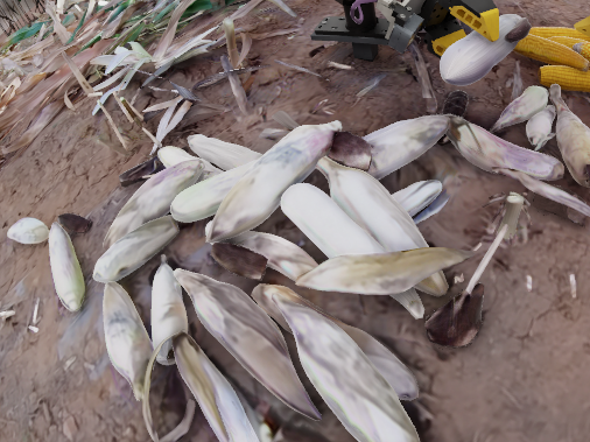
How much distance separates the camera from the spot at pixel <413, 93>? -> Around 55.5cm.
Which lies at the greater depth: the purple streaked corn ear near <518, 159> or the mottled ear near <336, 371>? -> The purple streaked corn ear.
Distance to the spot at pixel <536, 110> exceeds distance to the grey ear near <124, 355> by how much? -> The spot at pixel <536, 110> sits 8.4cm further back.
